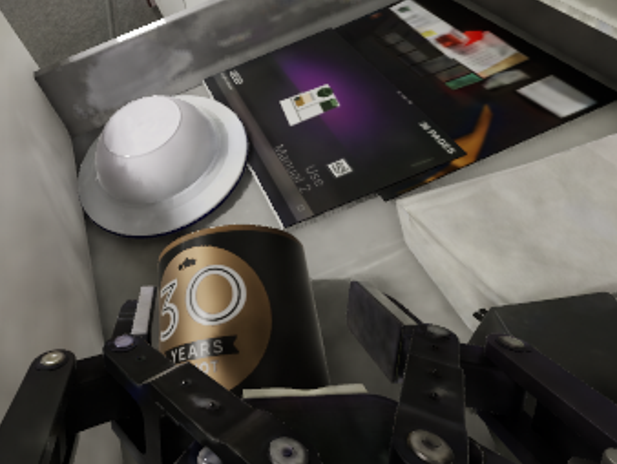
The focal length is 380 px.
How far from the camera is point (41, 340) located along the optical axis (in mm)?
167

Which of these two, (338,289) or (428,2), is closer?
(338,289)

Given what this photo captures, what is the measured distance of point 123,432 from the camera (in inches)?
3.81

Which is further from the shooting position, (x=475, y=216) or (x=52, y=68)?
(x=52, y=68)

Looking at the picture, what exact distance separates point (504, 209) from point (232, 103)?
240 mm

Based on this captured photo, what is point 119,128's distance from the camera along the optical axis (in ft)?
0.94

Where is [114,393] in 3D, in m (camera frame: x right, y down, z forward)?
(-0.055, 0.045, 0.096)

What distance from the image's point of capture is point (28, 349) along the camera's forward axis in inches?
6.05

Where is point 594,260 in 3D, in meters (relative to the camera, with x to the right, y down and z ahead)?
(0.149, 0.014, 0.268)

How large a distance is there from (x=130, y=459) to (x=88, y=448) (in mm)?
43

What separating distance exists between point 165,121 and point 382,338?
239 mm

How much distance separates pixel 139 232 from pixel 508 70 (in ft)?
1.14

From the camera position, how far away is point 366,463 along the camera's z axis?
0.262ft

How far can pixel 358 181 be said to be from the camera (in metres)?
0.32

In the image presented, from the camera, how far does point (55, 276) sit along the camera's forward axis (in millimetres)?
207

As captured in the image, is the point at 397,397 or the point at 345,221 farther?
the point at 345,221

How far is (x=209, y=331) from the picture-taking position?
169 millimetres

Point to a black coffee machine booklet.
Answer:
[338,121]
